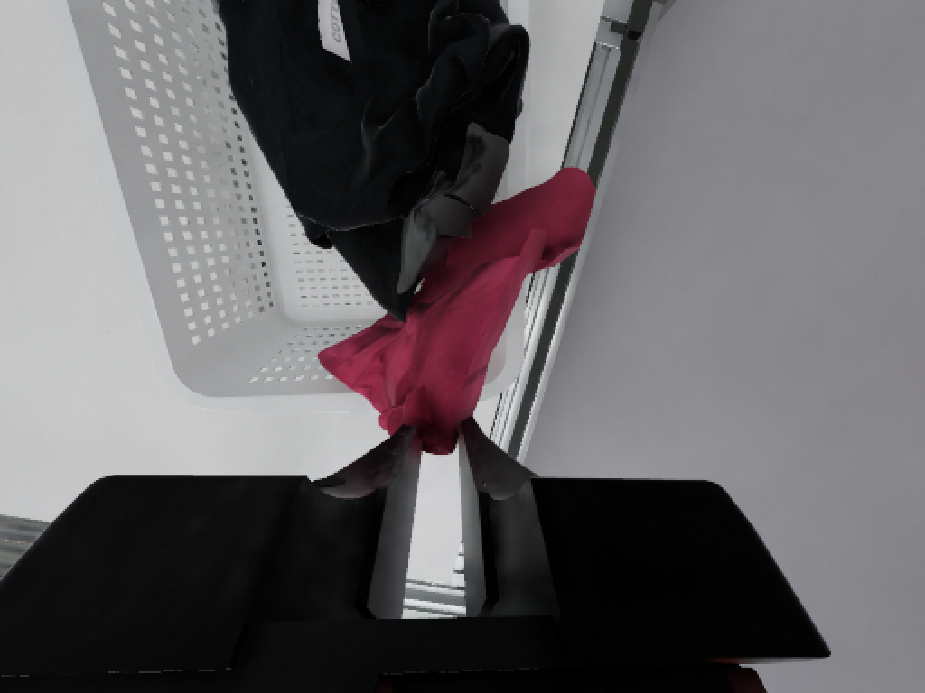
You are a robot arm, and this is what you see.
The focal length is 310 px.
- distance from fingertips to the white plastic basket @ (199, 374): 0.21 m
